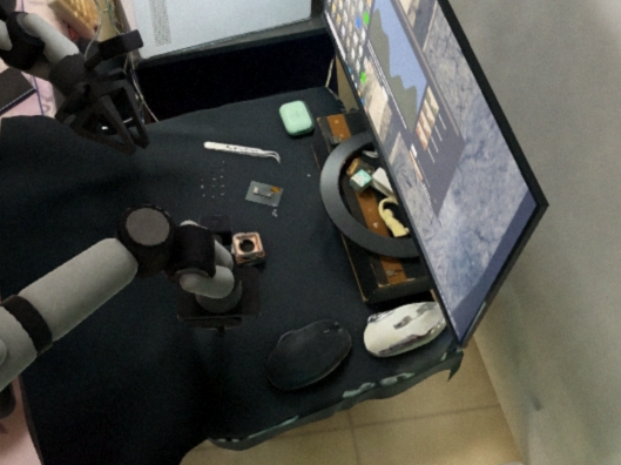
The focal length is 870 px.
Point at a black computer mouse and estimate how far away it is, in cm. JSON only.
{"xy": [309, 362], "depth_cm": 114.9}
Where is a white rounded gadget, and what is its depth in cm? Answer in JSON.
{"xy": [396, 334], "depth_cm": 117.6}
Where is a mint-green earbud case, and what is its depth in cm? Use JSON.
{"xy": [299, 112], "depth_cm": 134.2}
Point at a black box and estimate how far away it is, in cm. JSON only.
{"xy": [376, 285], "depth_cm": 118.5}
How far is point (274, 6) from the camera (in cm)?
129.2
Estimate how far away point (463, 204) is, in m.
0.934
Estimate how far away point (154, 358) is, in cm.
121.6
